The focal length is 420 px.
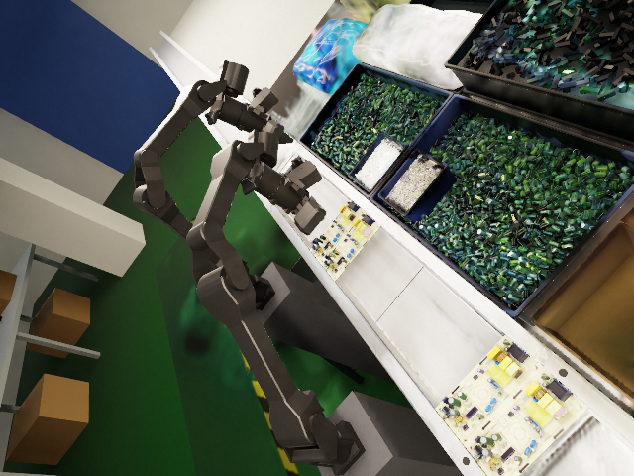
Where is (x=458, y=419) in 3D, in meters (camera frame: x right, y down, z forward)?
(0.190, 0.245, 0.563)

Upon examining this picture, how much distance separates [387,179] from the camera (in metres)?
0.876

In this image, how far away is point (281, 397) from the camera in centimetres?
65.3

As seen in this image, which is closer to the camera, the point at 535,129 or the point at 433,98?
the point at 535,129

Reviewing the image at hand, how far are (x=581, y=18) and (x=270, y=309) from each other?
2.759 ft

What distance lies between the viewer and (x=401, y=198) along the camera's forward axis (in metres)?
0.843

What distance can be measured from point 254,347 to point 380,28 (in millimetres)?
863

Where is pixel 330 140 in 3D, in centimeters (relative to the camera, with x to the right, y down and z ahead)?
(3.7, -26.7, 114.6)

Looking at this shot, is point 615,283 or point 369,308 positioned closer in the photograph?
point 615,283

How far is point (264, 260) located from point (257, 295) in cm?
136.6

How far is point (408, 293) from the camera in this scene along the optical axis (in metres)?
0.791

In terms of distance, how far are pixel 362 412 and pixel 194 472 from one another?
1.680 metres

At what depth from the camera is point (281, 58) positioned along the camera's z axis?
5.744 ft

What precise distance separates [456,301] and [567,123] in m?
0.331

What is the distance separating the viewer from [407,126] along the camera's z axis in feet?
3.128

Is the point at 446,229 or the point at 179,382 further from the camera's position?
the point at 179,382

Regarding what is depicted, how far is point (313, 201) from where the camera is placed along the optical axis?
0.831 m

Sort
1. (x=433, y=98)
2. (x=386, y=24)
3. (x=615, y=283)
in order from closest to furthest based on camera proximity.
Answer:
(x=615, y=283), (x=433, y=98), (x=386, y=24)

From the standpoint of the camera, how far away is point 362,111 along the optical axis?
1101 mm

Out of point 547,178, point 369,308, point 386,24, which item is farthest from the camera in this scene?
point 386,24

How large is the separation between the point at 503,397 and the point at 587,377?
0.121 meters

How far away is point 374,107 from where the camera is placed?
1.070m

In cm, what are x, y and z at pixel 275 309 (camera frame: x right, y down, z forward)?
(-10.3, 17.9, 104.4)
